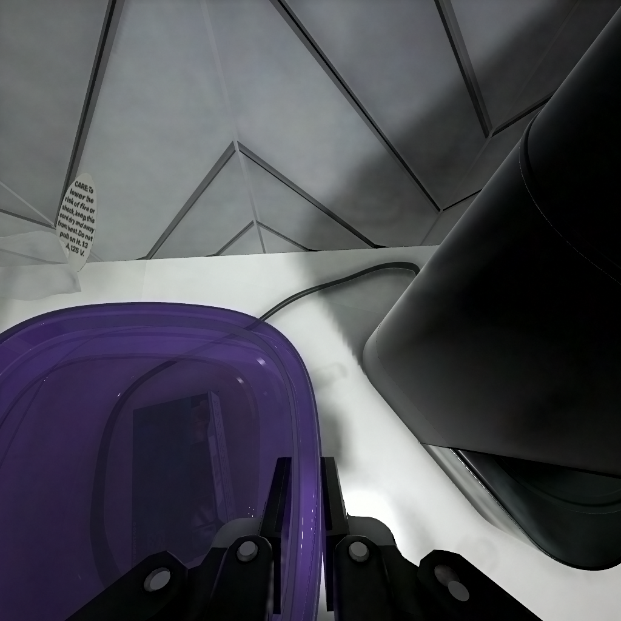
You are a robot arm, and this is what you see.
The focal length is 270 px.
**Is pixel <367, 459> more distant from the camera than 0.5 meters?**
No

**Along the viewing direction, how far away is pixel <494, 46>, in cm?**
12 centimeters

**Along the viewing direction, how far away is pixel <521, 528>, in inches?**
5 inches

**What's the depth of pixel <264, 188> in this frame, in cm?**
18 centimeters

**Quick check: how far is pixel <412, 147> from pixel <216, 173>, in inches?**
5 inches

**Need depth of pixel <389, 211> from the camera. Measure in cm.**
21 centimeters

